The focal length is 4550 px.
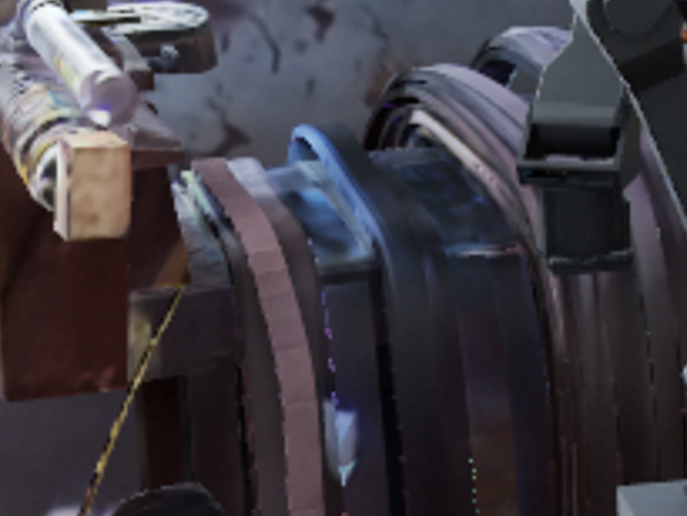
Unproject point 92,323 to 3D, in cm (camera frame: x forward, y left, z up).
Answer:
(358.1, 19.8, -5.1)

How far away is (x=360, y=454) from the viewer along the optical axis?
12.447 feet

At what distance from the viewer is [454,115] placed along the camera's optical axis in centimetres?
392.1

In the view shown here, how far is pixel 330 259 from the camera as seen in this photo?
380.5 cm

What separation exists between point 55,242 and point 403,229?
0.361 meters

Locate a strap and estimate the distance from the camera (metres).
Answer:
[269, 259], 3.748 metres

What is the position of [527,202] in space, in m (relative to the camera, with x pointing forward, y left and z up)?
(3.815, -0.155, 0.046)

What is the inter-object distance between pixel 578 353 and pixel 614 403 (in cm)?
5.2

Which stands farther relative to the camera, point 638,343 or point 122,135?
point 638,343

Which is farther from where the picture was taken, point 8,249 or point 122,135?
point 8,249

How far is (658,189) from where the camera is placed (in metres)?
3.801

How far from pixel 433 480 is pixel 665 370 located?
213 millimetres

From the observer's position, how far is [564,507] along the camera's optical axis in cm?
380.8

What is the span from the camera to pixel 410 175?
3954 millimetres

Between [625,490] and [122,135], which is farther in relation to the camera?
[122,135]

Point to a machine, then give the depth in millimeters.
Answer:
[18, 199], 3565 millimeters

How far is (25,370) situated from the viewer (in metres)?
3.567

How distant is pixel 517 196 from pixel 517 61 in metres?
0.198

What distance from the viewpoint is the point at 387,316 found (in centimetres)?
378.1
